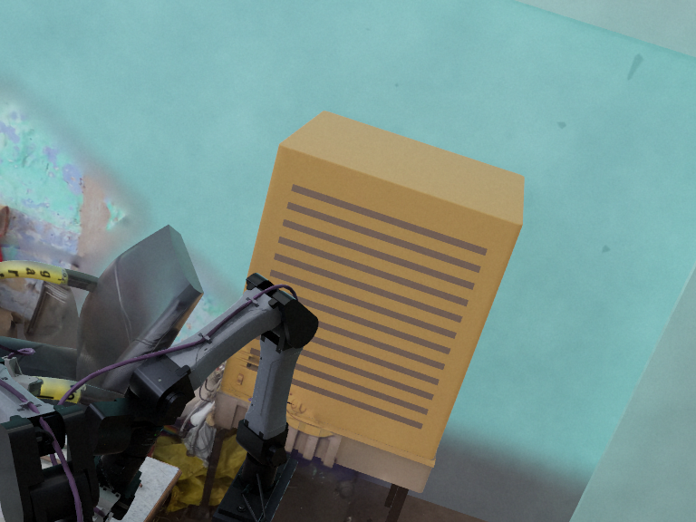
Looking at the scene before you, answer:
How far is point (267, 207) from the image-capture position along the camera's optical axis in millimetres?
2039

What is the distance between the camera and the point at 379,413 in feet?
7.157

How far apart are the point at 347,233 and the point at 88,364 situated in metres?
0.727

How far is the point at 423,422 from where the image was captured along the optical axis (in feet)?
7.099

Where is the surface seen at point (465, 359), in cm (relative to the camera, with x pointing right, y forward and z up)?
(30.1, 207.2, -25.2)

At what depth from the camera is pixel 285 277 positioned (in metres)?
2.097

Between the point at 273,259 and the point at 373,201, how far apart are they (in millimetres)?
312

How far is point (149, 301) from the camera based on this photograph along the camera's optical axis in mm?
1934

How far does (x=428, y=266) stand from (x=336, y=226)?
24.9 centimetres

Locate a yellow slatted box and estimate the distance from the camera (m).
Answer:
(385, 298), 2.059 m

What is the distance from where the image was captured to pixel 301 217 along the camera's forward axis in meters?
2.029

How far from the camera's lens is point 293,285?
6.896 feet

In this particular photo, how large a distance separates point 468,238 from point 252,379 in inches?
28.42

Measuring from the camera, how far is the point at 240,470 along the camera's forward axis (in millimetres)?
1535

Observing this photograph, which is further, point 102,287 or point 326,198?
point 102,287

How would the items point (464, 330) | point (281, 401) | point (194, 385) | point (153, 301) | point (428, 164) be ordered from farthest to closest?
point (428, 164) > point (464, 330) > point (153, 301) > point (281, 401) > point (194, 385)

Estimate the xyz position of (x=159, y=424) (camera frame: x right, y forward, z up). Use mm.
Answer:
(-271, 1175, -235)

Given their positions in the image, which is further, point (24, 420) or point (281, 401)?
point (281, 401)
